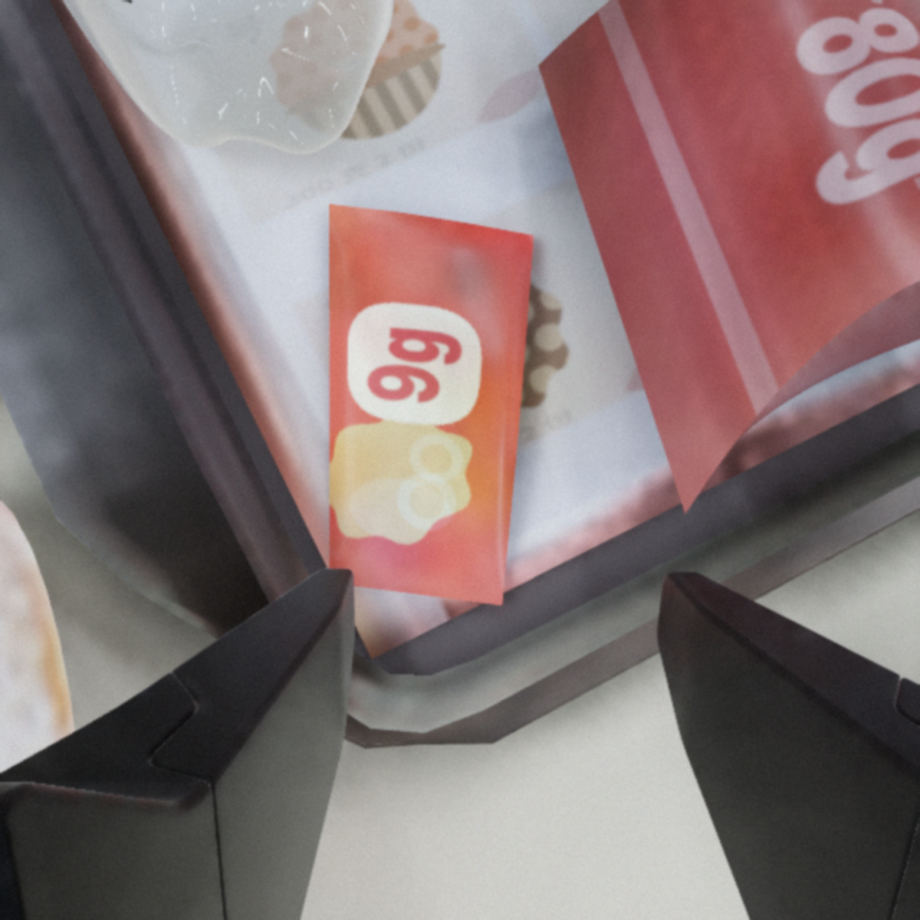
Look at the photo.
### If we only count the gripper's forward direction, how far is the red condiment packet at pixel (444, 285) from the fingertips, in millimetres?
86 millimetres.

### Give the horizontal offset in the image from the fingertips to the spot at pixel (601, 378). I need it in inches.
1.1 inches right.

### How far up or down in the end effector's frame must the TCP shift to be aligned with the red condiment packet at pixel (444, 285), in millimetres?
29 millimetres up.

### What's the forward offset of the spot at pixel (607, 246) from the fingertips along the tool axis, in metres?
0.077 metres.

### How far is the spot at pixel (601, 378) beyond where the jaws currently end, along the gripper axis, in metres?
0.084 metres.

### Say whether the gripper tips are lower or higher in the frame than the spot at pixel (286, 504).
Lower.

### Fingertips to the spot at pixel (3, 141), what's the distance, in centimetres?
14.7 centimetres.

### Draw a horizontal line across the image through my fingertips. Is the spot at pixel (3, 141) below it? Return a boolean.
False.

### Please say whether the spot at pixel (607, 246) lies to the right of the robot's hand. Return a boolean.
True

